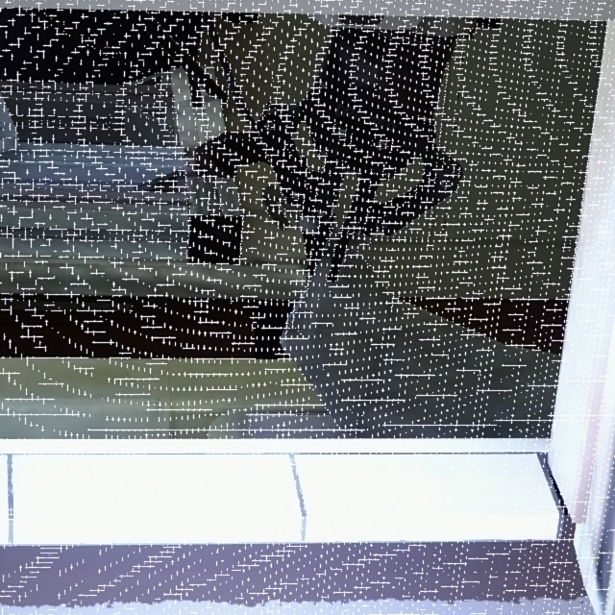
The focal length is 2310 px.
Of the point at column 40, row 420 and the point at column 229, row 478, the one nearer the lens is the point at column 229, row 478.
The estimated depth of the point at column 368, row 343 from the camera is 4.9 ft.
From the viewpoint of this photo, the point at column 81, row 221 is 5.4 ft away.
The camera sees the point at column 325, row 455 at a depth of 3.0 ft.
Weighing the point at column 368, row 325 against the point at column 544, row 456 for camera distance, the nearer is the point at column 544, row 456.
